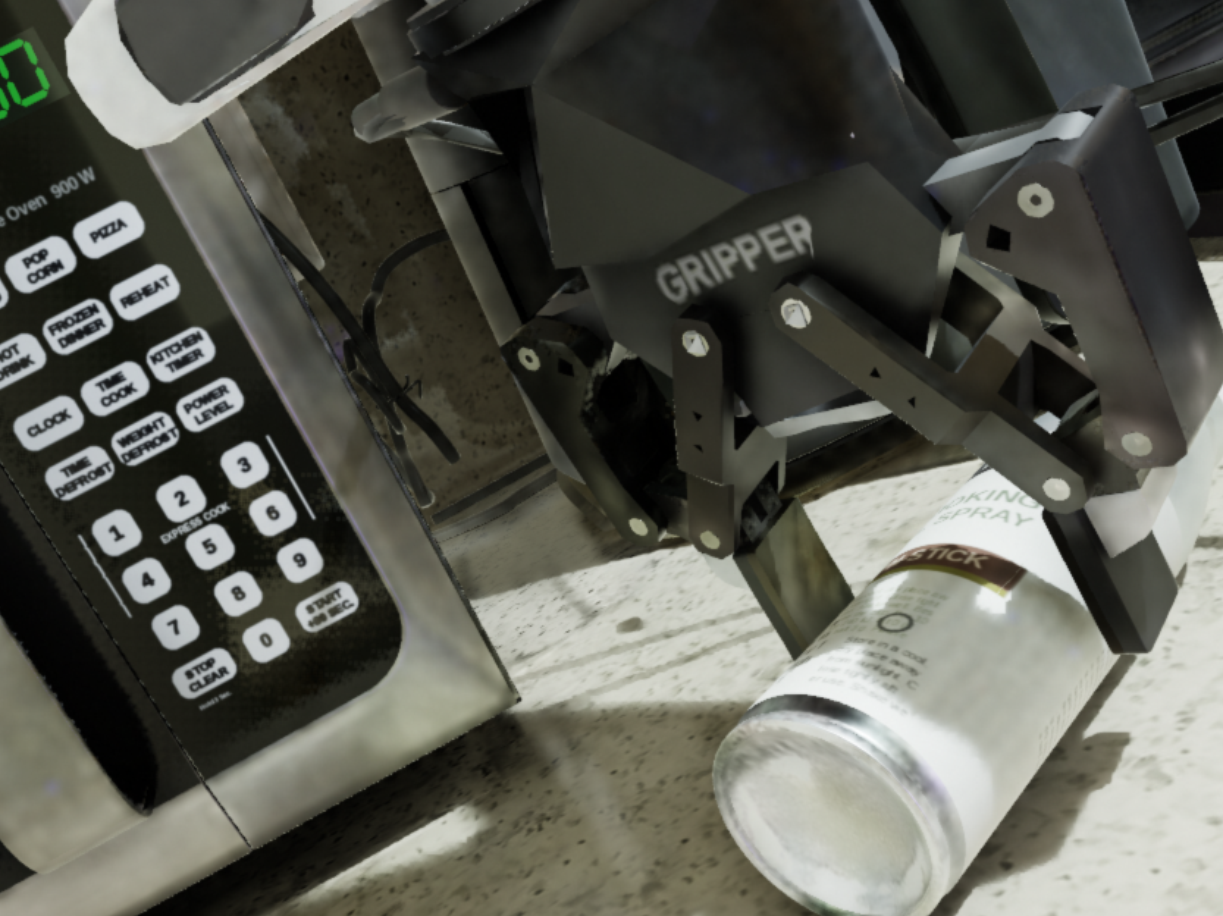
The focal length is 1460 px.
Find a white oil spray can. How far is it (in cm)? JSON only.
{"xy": [887, 761], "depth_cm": 26.4}
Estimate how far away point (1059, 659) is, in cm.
29.6
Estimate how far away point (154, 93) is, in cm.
23.2
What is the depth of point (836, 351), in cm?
26.7
